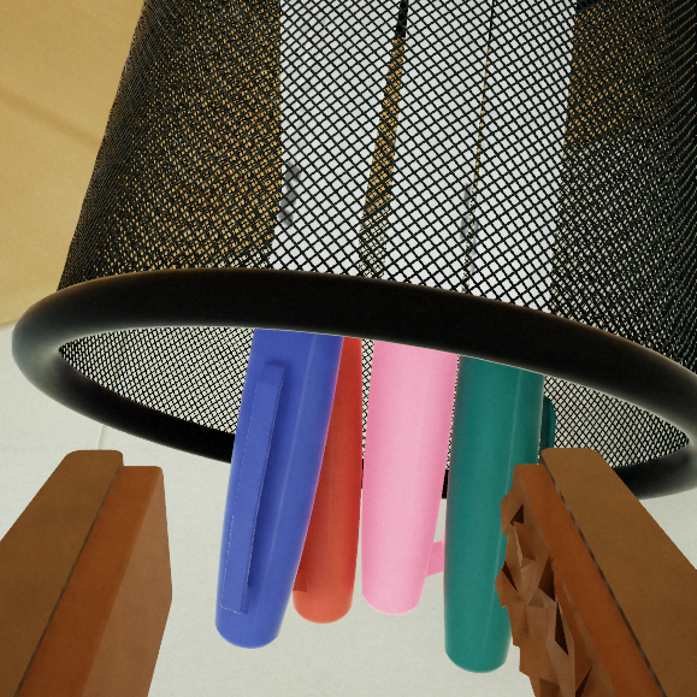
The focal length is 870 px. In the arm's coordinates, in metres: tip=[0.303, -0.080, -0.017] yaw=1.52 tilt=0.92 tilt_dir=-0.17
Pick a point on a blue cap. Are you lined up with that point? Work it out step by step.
Blue cap: at (259, 504)
Where the gripper would land if lowered vertically: (362, 322)
Gap right in the image ~ -0.011 m
Gap up in the image ~ -0.059 m
Image right, in the arm's axes = (cos(yaw), sin(yaw)) = (cos(1.52), sin(1.52)) = (0.051, 0.999)
Image up, in the arm's axes = (-sin(yaw), cos(yaw)) = (-0.999, 0.051)
Move = gap right * image right + gap up * image up = -0.011 * (0.051, 0.999) + (-0.059) * (-0.999, 0.051) = (0.058, -0.014) m
New position = tip + move = (0.303, -0.080) + (0.058, -0.014) = (0.361, -0.094) m
Distance to move = sqrt(0.058**2 + (-0.014)**2) = 0.060 m
Lined up (within 0.02 m)? 0.060 >= 0.02, so no
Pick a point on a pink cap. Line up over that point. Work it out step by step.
Pink cap: at (399, 471)
Where the gripper would land if lowered vertically: (362, 322)
Gap right in the image ~ 0.010 m
Gap up in the image ~ -0.070 m
Image right, in the arm's axes = (cos(yaw), sin(yaw)) = (cos(1.52), sin(1.52)) = (0.051, 0.999)
Image up, in the arm's axes = (-sin(yaw), cos(yaw)) = (-0.999, 0.051)
Move = gap right * image right + gap up * image up = 0.010 * (0.051, 0.999) + (-0.070) * (-0.999, 0.051) = (0.070, 0.006) m
New position = tip + move = (0.303, -0.080) + (0.070, 0.006) = (0.373, -0.074) m
Distance to move = sqrt(0.070**2 + 0.006**2) = 0.070 m
Already lined up (within 0.02 m)? 0.070 >= 0.02, so no
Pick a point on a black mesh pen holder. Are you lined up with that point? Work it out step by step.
Black mesh pen holder: at (648, 384)
Where the gripper would land if lowered vertically: (362, 322)
Gap right in the image ~ 0.026 m
Gap up in the image ~ -0.007 m
Image right, in the arm's axes = (cos(yaw), sin(yaw)) = (cos(1.52), sin(1.52)) = (0.051, 0.999)
Image up, in the arm's axes = (-sin(yaw), cos(yaw)) = (-0.999, 0.051)
Move = gap right * image right + gap up * image up = 0.026 * (0.051, 0.999) + (-0.007) * (-0.999, 0.051) = (0.008, 0.026) m
New position = tip + move = (0.303, -0.080) + (0.008, 0.026) = (0.311, -0.054) m
Distance to move = sqrt(0.008**2 + 0.026**2) = 0.027 m
Lined up (within 0.02 m)? 0.027 >= 0.02, so no
